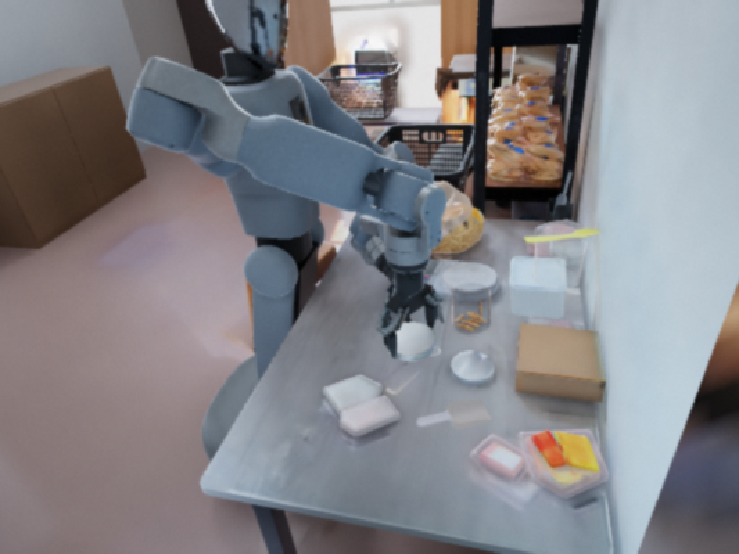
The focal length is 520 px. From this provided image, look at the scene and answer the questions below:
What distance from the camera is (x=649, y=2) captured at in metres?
0.881

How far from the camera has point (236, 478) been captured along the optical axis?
3.083 ft

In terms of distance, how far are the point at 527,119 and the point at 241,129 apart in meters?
1.256

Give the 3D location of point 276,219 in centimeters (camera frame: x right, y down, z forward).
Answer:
(-22.9, -14.2, 127.7)

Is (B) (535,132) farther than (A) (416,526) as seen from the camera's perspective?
Yes

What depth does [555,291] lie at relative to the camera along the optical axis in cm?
118.4

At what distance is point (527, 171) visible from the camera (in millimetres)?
1663

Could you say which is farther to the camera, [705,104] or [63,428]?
[63,428]

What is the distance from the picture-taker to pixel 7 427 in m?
2.107

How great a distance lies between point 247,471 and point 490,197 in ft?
3.729

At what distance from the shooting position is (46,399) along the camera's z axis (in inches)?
87.54

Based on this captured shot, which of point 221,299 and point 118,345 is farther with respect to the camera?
point 221,299

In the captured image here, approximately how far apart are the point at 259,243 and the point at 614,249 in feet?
2.788

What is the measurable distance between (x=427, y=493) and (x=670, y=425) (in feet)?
1.375

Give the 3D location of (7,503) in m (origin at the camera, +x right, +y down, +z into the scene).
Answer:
(-1.265, 0.792, 1.805)

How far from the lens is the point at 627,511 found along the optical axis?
0.775m

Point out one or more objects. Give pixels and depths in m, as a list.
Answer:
- small pink pack (494, 446): 0.923 m
- black plastic basket (393, 130): 2.438 m
- brown cardboard box (544, 373): 1.020 m
- snack bag (499, 157): 1.683 m

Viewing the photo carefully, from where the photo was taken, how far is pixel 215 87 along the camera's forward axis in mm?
698
